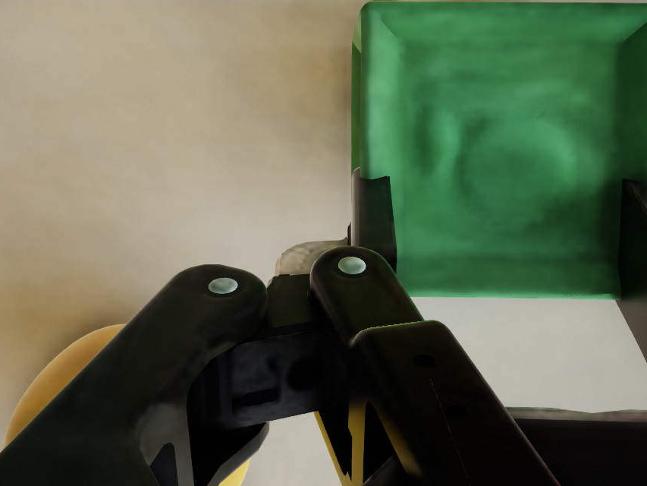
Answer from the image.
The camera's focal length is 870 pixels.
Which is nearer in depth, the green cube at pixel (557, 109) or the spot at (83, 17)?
green cube at pixel (557, 109)
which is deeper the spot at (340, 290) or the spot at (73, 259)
spot at (73, 259)
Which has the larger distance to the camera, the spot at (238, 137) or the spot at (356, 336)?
spot at (238, 137)
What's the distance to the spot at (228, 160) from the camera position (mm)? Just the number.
231
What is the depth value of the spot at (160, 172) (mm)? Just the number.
232
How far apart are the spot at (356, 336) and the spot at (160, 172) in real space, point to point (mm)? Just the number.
139
